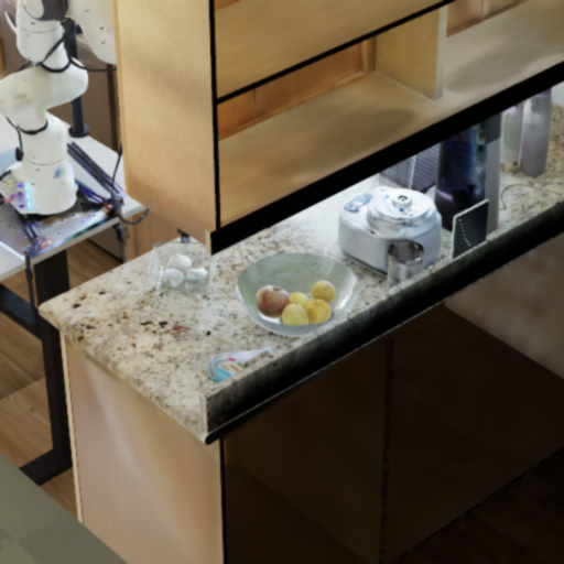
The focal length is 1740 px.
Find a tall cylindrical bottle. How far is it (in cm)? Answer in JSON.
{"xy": [534, 118], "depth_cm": 464.0}
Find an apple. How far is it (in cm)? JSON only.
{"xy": [266, 300], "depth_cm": 415.0}
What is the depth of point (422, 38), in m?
4.008
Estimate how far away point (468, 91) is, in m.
4.096
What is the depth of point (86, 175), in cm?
475.1
